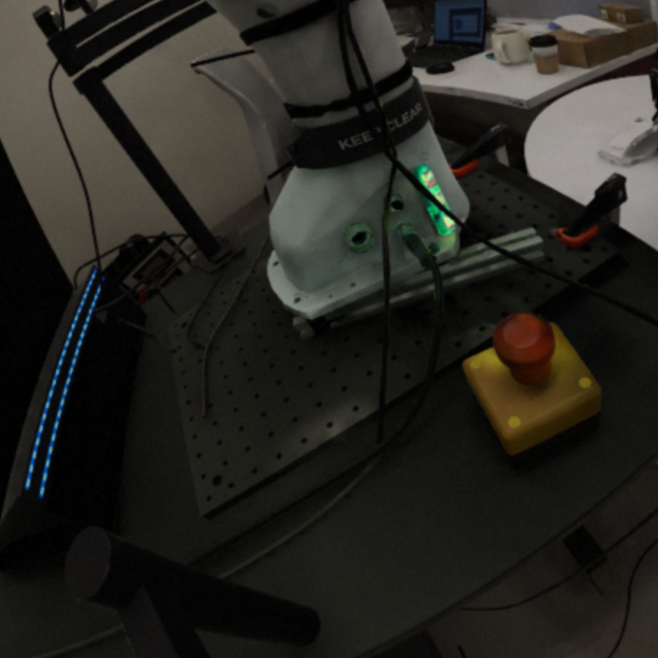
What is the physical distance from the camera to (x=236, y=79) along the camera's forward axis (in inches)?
53.33

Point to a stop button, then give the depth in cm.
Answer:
(522, 411), 24.7 cm

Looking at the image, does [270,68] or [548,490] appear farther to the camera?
[270,68]

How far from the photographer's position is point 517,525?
0.812ft

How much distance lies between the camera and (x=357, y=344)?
40.3cm

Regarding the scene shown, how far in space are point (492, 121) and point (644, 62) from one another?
1220 mm

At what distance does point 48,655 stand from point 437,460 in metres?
0.452

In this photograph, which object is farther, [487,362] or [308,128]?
[308,128]

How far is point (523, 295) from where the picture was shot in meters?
0.361

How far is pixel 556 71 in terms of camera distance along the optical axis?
94.2 cm

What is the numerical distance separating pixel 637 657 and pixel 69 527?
3.746 feet

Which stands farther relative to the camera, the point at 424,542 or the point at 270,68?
the point at 270,68

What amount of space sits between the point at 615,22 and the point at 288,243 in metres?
1.421

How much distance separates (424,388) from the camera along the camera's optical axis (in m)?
0.309

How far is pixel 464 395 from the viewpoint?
33.1cm

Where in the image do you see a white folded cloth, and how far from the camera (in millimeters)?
(645,145), 597 millimeters

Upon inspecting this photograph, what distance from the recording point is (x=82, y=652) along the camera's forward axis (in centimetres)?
30.0

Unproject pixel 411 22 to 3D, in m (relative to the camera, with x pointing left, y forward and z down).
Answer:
(-0.433, 2.016, -1.732)

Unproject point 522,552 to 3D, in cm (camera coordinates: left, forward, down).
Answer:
(-12.4, 23.4, 14.0)
